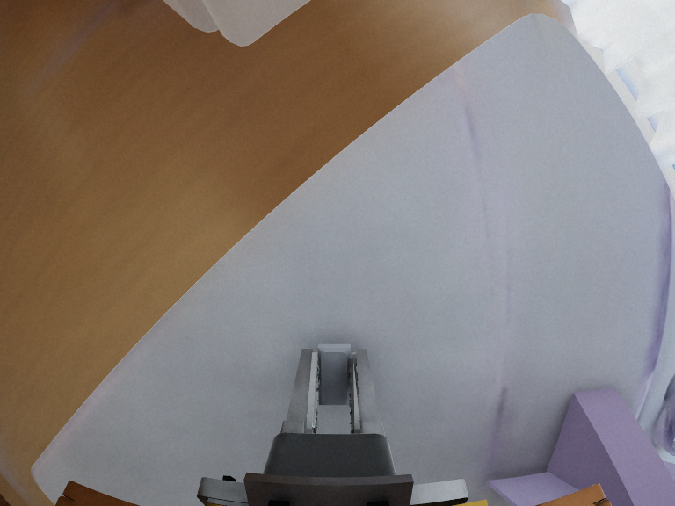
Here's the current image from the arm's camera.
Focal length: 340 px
What's the camera depth reading for the spot at pixel (342,388) in centimeters? Round it. Reply in plain English.
Approximately 14 centimeters.
What's the camera depth reading for the spot at pixel (617,483) in centimeters? Round it. Reply in plain English.
Approximately 10 centimeters.
What's the camera depth reading for the spot at pixel (354,386) in centimeters? Round it. Reply in plain English.
Approximately 12 centimeters.
What's the camera depth reading for the spot at pixel (313,500) in centimeters? Round it. Reply in plain English.
Approximately 4 centimeters.
